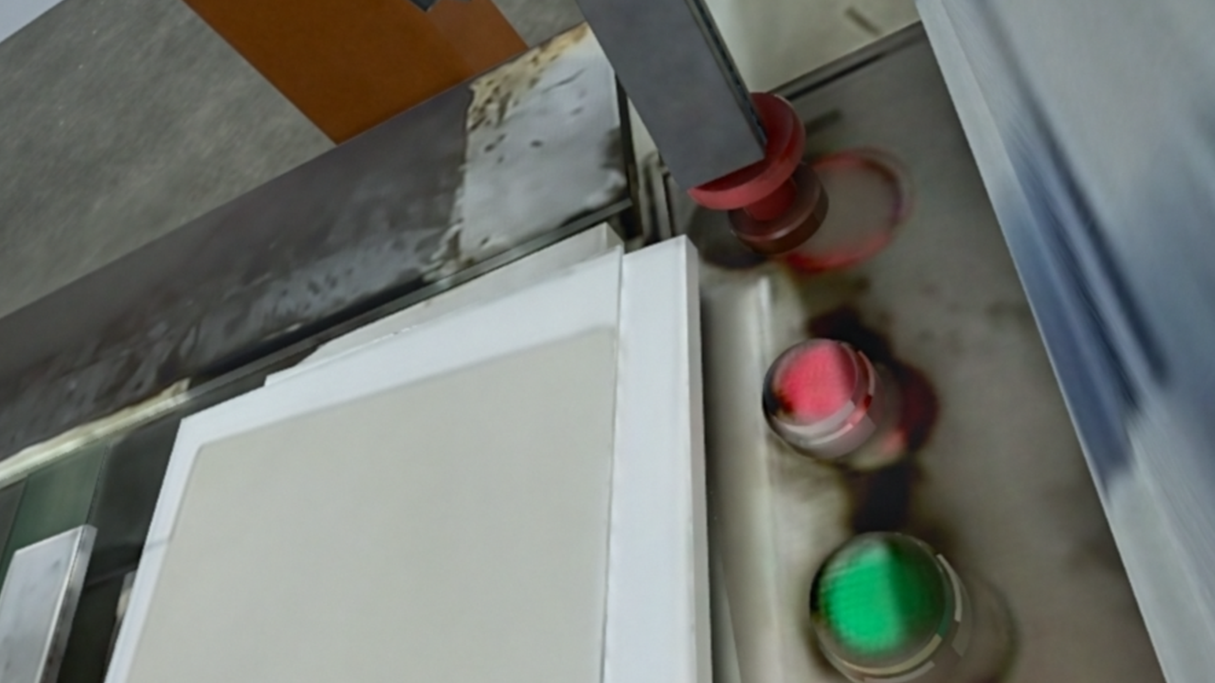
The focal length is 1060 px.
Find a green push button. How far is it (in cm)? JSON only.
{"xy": [894, 619], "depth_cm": 21.6}
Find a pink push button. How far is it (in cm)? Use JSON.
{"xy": [826, 386], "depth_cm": 25.4}
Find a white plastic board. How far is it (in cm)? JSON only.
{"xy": [646, 642], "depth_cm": 23.1}
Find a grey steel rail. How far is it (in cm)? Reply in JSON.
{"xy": [7, 399], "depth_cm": 49.9}
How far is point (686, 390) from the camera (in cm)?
26.2
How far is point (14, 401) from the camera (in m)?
0.49
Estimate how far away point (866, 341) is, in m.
0.27
